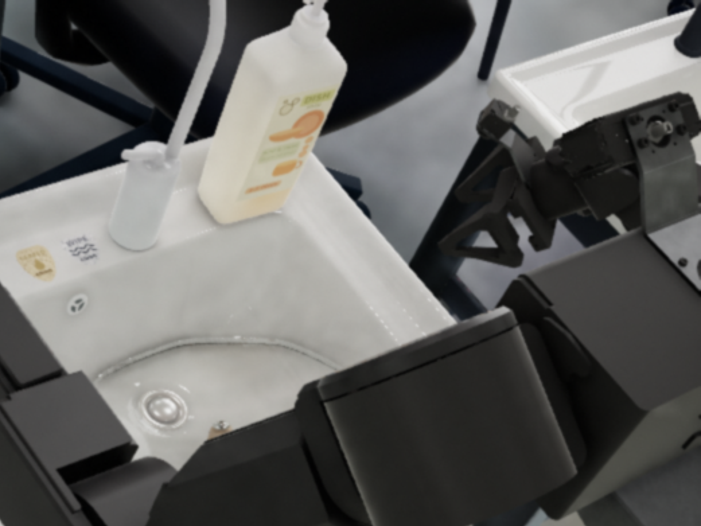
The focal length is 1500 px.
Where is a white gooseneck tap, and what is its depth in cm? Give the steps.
Pixel: (151, 203)
Edges: (126, 250), (162, 142)
Apparent span = √((162 − 126)² + (250 − 142)²) = 114 px
Physical span ≈ 12.7 cm
Distance from the camera = focal length × physical span / apparent span = 1500 × 12.7 / 114 = 167.1 cm
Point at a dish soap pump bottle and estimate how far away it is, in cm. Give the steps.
Pixel: (269, 159)
Edges: (223, 109), (313, 147)
Apparent span = √((313 − 223)² + (147 − 109)²) = 98 px
Physical span ≈ 11.0 cm
Distance from the camera = focal length × physical span / apparent span = 1500 × 11.0 / 98 = 168.4 cm
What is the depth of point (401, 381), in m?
0.82
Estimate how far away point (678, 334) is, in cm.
88.4
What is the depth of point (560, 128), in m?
1.92
